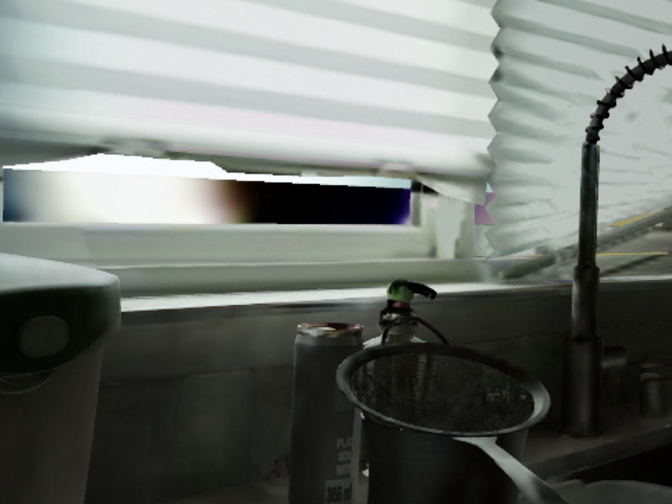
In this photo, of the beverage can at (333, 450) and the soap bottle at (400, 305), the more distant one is the soap bottle.
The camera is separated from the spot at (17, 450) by 18 inches.
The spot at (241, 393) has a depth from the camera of 37 inches.
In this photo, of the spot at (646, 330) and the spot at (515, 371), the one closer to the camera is the spot at (515, 371).
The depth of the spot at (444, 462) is 17 inches.
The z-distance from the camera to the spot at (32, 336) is 17 inches.
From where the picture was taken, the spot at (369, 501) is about 19 inches away.
